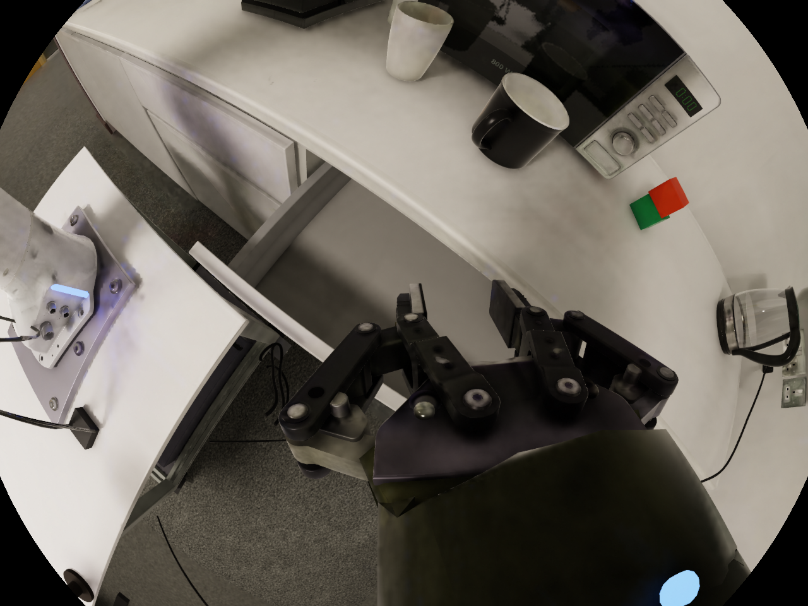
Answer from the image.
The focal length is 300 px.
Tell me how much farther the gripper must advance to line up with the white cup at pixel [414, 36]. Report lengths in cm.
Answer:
20.7
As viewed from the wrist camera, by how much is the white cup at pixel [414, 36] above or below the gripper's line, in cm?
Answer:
23.6 up
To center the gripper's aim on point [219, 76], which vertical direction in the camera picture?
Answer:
up
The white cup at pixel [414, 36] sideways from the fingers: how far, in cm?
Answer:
1.5 to the left
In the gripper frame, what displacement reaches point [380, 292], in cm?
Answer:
6.2 to the left, 11.8 down, 27.5 forward
